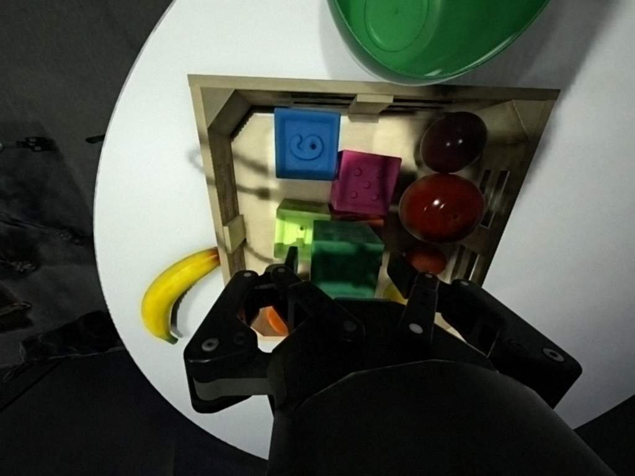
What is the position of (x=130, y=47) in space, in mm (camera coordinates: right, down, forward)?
(-715, -729, 754)

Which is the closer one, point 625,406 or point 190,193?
point 190,193

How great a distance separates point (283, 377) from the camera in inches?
2.46

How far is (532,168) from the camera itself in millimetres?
235

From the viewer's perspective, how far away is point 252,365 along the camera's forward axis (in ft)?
0.235

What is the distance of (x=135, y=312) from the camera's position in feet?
0.984

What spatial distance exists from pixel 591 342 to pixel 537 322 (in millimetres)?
126

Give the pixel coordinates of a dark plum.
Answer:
(467,139)

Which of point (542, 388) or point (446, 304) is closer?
point (542, 388)

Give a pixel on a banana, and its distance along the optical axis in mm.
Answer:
(155,322), 268 mm

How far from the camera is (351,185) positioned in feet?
0.607

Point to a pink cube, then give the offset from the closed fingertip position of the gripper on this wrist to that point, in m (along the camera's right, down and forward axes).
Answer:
[374, 188], offset (0.032, -0.060, 0.011)

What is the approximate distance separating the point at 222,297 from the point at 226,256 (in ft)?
0.426

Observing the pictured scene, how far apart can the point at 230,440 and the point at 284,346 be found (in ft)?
1.868

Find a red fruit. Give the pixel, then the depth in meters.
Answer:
(431,195), 0.184 meters

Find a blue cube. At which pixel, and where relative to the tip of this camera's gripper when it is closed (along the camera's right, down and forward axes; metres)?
[294, 138], offset (-0.042, -0.098, -0.008)

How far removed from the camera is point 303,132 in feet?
0.550

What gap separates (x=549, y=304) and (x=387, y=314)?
0.406 metres

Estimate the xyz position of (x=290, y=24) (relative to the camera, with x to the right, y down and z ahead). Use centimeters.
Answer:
(-2.5, -19.9, 18.4)

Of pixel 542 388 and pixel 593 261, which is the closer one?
pixel 542 388

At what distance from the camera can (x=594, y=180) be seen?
24.2 centimetres

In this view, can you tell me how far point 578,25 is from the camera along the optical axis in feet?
0.617
